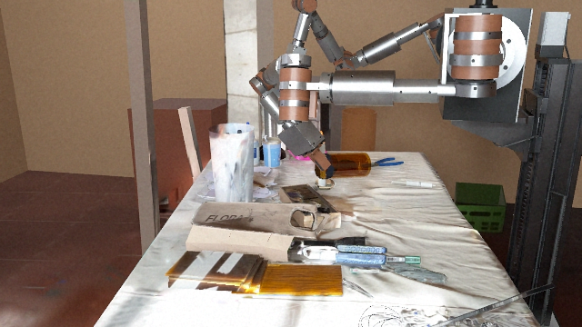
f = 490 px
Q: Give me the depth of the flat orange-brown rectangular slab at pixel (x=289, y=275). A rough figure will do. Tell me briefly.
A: About 103 cm.
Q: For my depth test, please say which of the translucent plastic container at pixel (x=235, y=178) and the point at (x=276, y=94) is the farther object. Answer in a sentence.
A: My answer is the point at (x=276, y=94).
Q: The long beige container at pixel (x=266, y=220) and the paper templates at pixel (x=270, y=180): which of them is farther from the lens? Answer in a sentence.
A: The paper templates are further.
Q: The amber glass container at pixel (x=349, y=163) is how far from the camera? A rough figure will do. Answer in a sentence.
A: I'd estimate 141 cm.
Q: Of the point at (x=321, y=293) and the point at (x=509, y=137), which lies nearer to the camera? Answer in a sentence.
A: The point at (x=321, y=293) is nearer.
